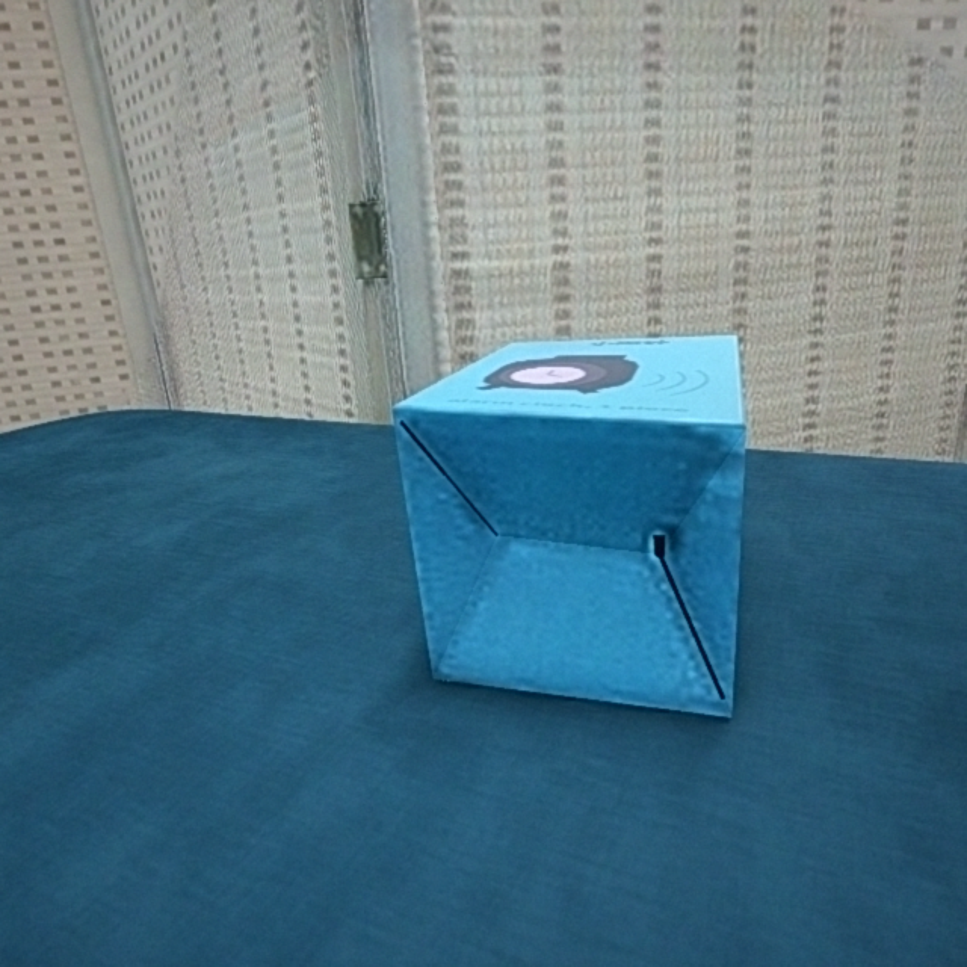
Not the length, the width: how wide is the light blue box in cm? Reply in plain English. In reality, the light blue box is 7.3 cm wide.
Please tell me the depth of the light blue box as seen from the camera. Answer in cm. Reply in plain English. The light blue box has a depth from the camera of 16.4 cm.
